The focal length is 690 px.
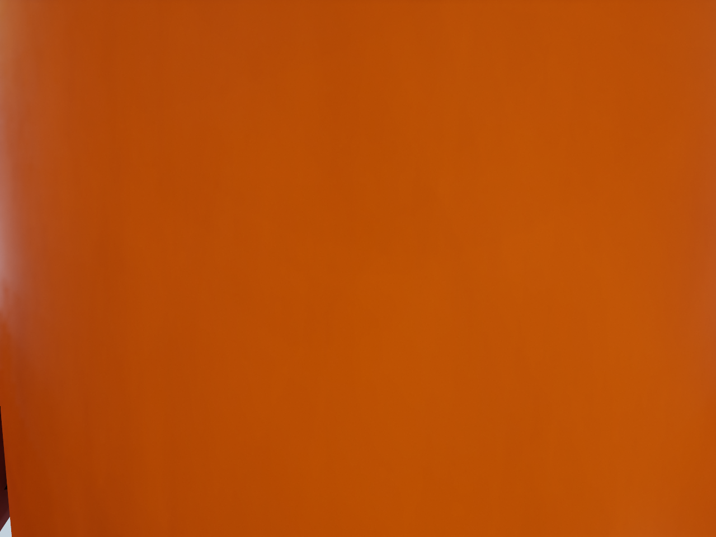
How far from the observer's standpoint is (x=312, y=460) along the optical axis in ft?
0.104

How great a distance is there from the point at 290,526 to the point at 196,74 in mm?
21

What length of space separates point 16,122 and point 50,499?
21 millimetres

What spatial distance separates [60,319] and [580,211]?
2.7cm

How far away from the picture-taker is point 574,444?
0.108 feet

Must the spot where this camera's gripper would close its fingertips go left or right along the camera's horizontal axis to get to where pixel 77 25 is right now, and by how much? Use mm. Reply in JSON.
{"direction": "left", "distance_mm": 16}

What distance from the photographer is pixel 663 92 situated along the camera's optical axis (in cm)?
3.4

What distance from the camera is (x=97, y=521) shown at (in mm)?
36

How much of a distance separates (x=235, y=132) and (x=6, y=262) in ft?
0.061

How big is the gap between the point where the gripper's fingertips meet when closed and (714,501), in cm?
3.9

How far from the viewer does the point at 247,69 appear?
3.2cm

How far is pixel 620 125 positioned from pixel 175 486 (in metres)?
0.027

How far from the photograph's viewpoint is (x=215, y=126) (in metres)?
0.032

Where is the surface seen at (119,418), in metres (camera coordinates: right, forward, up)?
(-0.012, 0.035, -0.008)

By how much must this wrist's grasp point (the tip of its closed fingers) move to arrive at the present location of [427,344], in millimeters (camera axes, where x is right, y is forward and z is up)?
(1, -41, 1)

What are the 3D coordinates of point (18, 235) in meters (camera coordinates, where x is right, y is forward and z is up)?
(-0.019, 0.039, 0.002)

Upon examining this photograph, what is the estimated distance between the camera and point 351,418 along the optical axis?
31mm

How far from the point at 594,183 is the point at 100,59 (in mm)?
25

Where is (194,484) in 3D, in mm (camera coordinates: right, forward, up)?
(-8, 33, -10)

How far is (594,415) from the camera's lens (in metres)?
0.033

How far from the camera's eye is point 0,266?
0.138 feet
